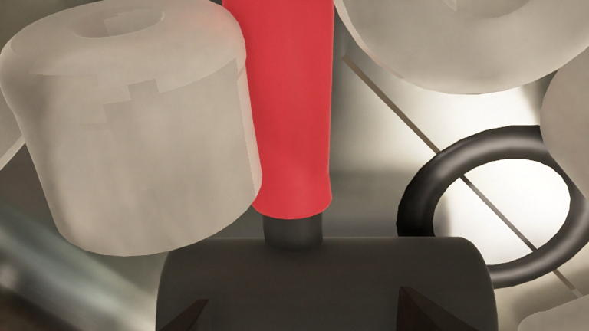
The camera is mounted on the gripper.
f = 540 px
You point straight at pixel 284,64 after moving 0 cm to the left and 6 cm up.
The gap between the jaw tips and pixel 473,144 is about 8 cm.
Pointing the fingers straight at pixel 285,80 calls for a shift of 0 cm to the left and 5 cm up.
The estimated depth of pixel 285,80 from the camera is 14 cm.
For the fingertips to be even with pixel 284,64, the arm must advance 2 cm.
